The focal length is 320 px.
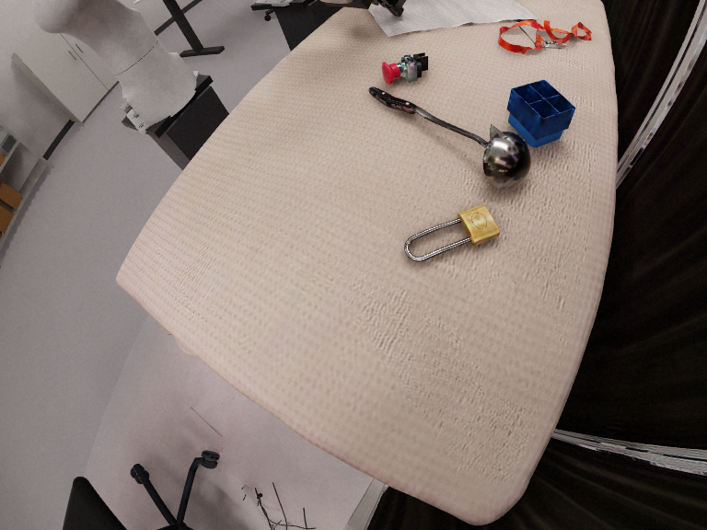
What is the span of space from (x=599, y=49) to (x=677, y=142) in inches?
11.98

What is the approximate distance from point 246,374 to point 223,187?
26.3 cm

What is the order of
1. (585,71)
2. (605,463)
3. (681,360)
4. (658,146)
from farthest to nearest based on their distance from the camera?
(585,71)
(605,463)
(658,146)
(681,360)

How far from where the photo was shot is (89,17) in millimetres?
277

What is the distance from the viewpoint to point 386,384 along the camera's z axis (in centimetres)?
29.0

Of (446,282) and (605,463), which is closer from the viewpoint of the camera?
(446,282)

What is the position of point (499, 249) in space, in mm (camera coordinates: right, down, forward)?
(153, -16, 317)

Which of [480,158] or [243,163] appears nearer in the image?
[480,158]

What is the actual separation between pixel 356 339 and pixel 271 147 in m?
0.30

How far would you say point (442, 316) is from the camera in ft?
1.00

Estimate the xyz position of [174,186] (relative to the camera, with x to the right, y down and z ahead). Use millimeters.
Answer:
(-288, -127, 457)

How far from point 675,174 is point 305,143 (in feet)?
1.78

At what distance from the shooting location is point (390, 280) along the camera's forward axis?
328 mm

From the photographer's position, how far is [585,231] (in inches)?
11.83

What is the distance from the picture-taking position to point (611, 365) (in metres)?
0.48

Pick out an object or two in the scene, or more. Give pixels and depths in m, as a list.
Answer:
- orange lanyard (552, 42): 0.426 m
- brass padlock (470, 223): 0.319 m
- red push button switch (413, 67): 0.415 m
- silver ladle (502, 173): 0.316 m
- blue box (545, 126): 0.318 m

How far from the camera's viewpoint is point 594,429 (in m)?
0.48

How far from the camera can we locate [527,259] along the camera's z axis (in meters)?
0.31
